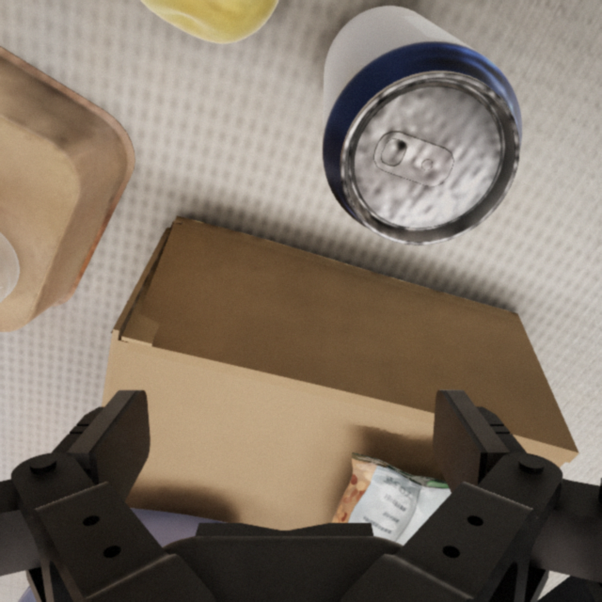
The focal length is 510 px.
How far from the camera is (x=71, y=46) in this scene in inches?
11.18

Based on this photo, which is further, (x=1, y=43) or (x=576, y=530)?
(x=1, y=43)

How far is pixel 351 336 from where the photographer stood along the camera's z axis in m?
0.291

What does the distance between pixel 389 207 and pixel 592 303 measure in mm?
270

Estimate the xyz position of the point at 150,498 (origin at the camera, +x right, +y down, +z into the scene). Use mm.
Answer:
(-94, 122, 314)

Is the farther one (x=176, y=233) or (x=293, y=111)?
(x=176, y=233)

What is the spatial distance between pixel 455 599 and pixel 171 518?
284mm

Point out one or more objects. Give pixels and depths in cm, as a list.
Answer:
- blue drink can [454,134]: 15.3 cm

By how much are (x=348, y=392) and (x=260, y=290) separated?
8.4 centimetres

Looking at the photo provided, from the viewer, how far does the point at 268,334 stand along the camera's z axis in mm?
272

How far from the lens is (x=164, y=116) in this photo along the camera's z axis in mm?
303

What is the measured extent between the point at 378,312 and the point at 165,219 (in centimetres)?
15.6

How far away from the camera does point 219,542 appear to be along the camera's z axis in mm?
85

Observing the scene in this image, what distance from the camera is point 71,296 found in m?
0.380

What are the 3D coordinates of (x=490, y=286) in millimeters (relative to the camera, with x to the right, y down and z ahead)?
(135, -10, 361)

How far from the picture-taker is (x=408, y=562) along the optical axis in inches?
2.85

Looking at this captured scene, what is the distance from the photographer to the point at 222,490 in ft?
1.005

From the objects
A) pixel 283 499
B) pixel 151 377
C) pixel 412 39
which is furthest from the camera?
pixel 283 499
